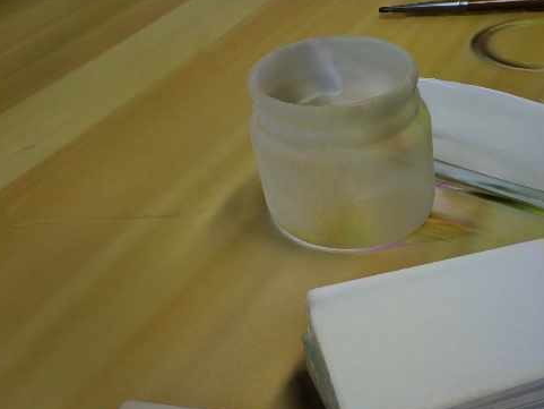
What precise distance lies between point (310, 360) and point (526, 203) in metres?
0.091

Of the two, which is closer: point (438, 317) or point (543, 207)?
point (438, 317)

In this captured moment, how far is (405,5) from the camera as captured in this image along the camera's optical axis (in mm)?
357

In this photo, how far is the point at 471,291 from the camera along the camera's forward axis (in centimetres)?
16.6

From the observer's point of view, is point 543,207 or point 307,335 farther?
point 543,207

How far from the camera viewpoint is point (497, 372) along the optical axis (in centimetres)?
14.4

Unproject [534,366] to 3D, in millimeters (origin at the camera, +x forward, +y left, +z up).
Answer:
(144, -53, -33)

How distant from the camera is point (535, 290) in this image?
163 mm

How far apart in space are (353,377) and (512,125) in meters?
0.125

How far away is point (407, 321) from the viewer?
0.160m

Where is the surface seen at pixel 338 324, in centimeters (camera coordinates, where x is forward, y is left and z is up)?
(16.3, -1.5, -2.7)

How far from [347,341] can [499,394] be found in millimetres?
34

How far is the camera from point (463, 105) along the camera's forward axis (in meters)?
0.247

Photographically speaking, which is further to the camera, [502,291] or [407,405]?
[502,291]

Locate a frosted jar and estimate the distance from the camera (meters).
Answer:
(344,130), 0.197 meters

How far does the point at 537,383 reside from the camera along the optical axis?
142 millimetres

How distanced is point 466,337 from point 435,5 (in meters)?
0.237

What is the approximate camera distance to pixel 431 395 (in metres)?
0.142
